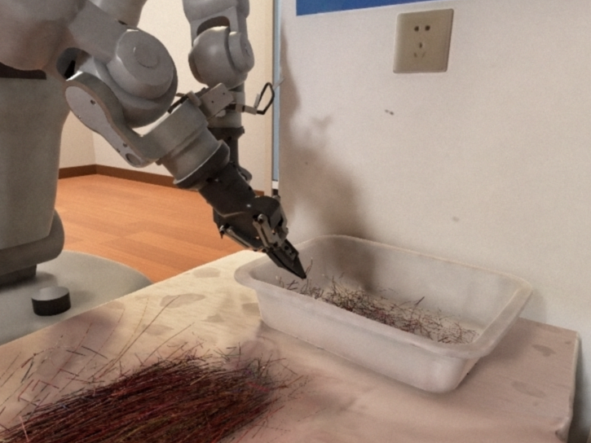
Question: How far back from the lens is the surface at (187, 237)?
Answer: 2091 mm

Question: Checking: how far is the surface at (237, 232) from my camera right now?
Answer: 542 mm

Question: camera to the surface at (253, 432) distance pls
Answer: 448 mm

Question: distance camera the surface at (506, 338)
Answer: 647 mm

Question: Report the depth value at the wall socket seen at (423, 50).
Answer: 720 mm

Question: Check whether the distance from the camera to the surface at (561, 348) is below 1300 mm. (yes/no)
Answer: yes

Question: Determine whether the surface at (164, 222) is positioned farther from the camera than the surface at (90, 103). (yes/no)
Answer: yes

